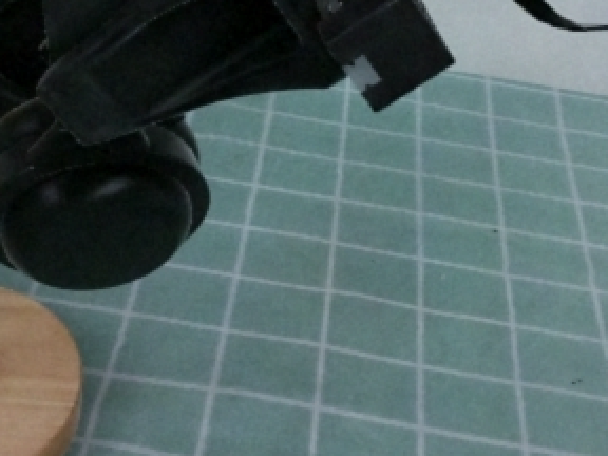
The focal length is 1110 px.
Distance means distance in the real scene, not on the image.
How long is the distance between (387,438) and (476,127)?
0.274 metres

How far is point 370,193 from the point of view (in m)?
0.638

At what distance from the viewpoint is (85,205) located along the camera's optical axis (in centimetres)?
30.1

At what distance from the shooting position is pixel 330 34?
8.21 inches

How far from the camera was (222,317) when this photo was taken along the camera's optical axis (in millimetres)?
541

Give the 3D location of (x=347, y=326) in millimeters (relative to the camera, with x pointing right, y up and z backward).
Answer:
(21, -48, -549)

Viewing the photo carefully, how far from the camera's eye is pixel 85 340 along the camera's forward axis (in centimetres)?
51.7

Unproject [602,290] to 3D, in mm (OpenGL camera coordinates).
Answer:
(161, -33, -604)

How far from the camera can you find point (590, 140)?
72.0 centimetres

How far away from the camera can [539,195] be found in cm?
66.4

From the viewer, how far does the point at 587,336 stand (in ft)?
1.880

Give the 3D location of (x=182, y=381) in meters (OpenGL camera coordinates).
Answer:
(-0.055, -0.069, -0.506)

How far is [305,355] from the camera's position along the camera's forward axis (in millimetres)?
530
